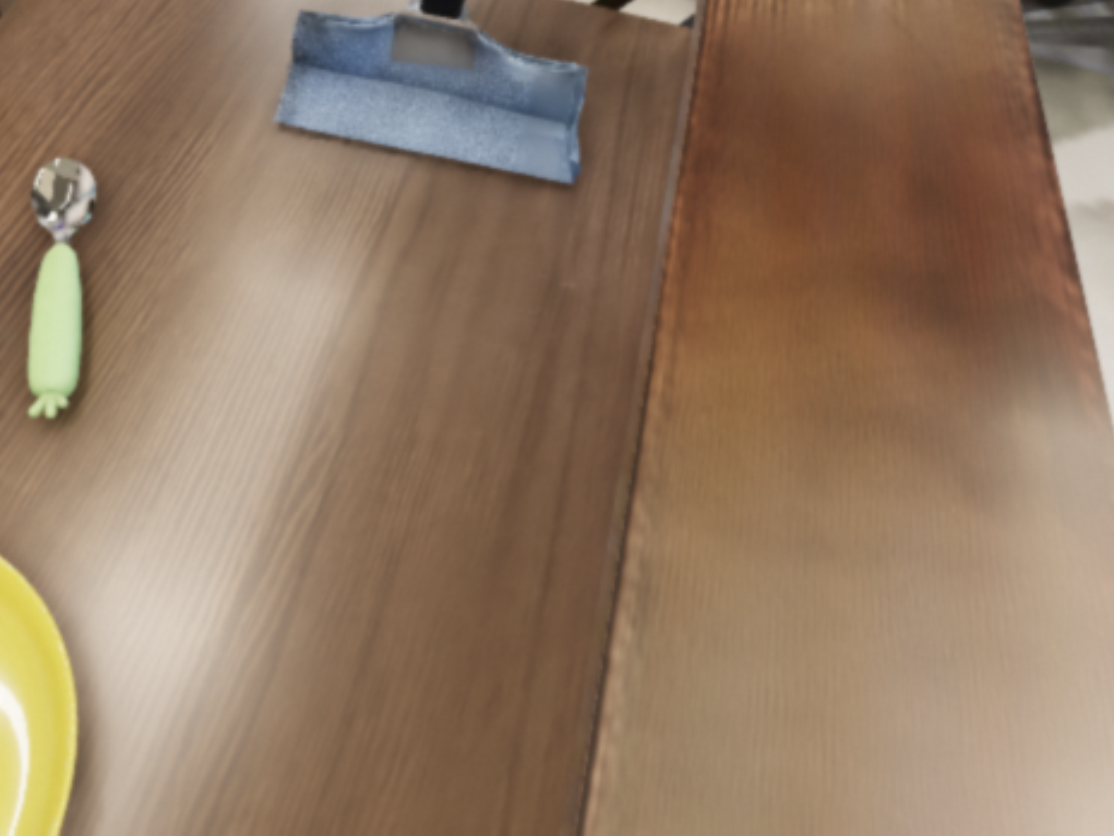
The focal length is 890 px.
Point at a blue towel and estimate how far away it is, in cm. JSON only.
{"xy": [402, 94], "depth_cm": 51.0}
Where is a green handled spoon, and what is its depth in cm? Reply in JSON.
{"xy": [66, 193], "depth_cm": 45.5}
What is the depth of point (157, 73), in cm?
52.5
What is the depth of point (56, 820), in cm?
27.8
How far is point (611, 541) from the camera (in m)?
0.242
